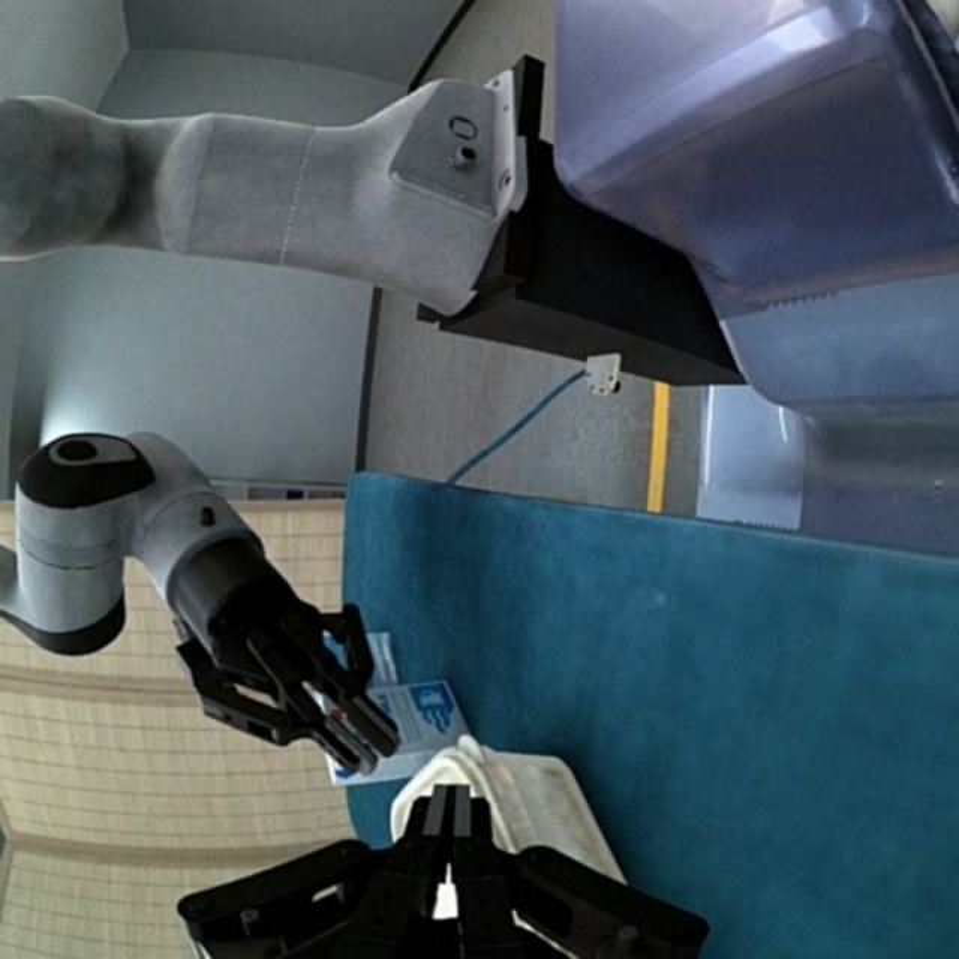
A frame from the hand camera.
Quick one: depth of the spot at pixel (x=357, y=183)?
Somewhere near 0.260 metres.
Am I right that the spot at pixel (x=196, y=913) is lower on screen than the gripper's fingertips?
Yes.
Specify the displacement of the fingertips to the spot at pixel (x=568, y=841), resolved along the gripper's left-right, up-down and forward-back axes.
Estimate: 0.051 metres right, 0.042 metres down and 0.034 metres forward.
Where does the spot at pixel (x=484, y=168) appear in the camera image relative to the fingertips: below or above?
The spot at pixel (x=484, y=168) appears above the fingertips in the camera image.
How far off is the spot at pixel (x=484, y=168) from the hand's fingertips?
I estimate 0.371 metres.
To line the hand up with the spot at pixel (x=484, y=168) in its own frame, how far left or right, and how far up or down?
In the gripper's frame, pointing the fingers straight at the spot at pixel (x=484, y=168) calls for a shift of 0.014 metres right and 0.355 metres up.
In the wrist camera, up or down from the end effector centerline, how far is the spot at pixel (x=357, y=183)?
0.324 metres up relative to the gripper axis.
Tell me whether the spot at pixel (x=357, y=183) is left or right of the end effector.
Left, that's it.
